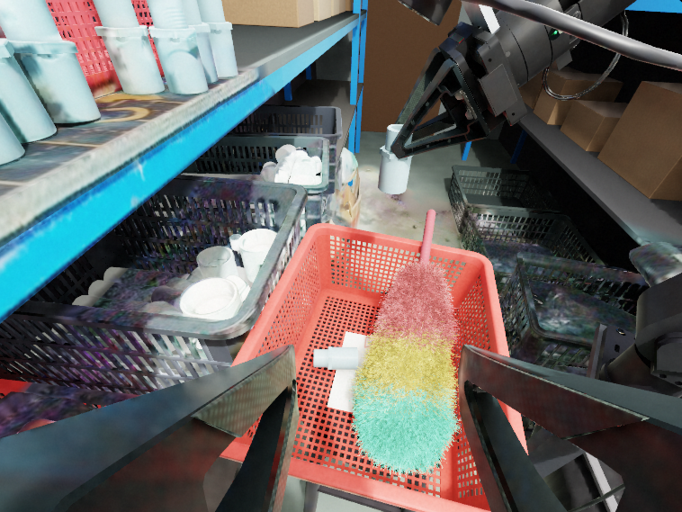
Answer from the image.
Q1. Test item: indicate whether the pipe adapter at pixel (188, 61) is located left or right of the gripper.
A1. left

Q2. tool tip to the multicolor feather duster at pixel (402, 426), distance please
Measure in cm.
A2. ~25.1 cm

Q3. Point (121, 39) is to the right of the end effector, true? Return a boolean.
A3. false

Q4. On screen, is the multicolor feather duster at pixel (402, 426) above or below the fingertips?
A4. below

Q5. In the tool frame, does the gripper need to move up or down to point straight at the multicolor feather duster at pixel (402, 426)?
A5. down

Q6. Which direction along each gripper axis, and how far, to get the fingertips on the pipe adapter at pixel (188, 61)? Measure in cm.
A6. 14.3 cm left, then 15.0 cm up, then 22.1 cm forward

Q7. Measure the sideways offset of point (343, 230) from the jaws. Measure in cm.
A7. 1.7 cm left

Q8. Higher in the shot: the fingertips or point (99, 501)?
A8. the fingertips

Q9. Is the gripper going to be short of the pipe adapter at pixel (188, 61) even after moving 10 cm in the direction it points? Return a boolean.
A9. true

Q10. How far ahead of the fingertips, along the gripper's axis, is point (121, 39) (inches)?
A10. ~8.0 in

